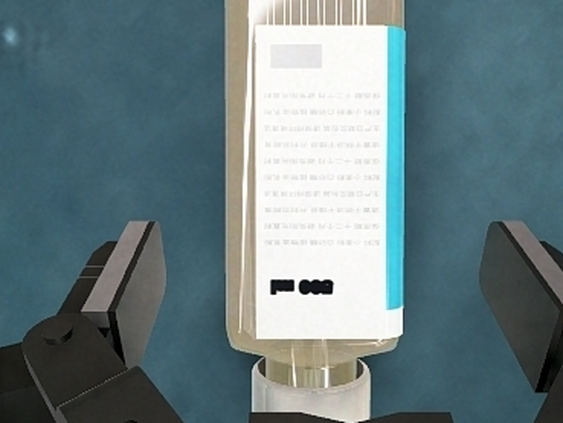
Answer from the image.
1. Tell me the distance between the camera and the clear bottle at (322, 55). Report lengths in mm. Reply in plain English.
Judging by eye, the clear bottle at (322, 55) is 157mm from the camera.
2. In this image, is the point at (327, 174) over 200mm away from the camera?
no
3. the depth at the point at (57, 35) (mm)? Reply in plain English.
The estimated depth of the point at (57, 35) from the camera is 212mm.
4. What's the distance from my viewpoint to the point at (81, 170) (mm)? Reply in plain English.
From where the picture was taken, the point at (81, 170) is about 215mm away.
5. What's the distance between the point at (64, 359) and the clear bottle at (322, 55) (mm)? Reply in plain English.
Between the point at (64, 359) and the clear bottle at (322, 55), the distance is 111mm.
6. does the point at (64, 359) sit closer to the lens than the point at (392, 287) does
yes
